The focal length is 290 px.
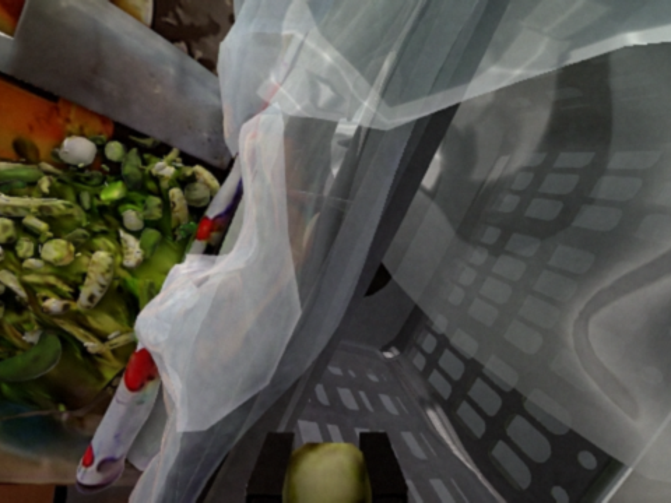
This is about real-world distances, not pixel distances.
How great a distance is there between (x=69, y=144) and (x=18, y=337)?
186 millimetres

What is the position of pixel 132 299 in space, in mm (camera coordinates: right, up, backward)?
(-205, -49, -288)

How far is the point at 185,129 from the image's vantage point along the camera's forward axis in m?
0.282

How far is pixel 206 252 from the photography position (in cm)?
30.2

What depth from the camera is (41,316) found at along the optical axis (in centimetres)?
25.2

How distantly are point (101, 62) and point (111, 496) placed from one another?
5.619 feet

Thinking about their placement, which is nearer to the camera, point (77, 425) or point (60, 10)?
point (60, 10)

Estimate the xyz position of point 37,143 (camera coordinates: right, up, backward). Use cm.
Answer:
(-26.6, 9.7, -25.3)

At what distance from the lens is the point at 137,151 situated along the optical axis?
0.903ft

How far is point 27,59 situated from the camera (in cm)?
22.8

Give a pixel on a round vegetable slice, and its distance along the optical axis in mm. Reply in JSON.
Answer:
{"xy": [73, 151], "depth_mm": 251}

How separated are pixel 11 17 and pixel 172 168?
0.508 feet

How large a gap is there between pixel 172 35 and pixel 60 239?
207 millimetres

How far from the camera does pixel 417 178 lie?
0.097m

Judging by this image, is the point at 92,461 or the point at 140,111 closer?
the point at 140,111

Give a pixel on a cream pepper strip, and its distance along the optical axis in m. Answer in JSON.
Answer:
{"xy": [176, 218], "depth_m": 0.291}

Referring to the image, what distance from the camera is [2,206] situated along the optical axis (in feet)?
0.735

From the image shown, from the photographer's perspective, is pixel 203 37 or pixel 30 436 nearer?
pixel 203 37

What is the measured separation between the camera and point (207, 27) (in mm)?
269
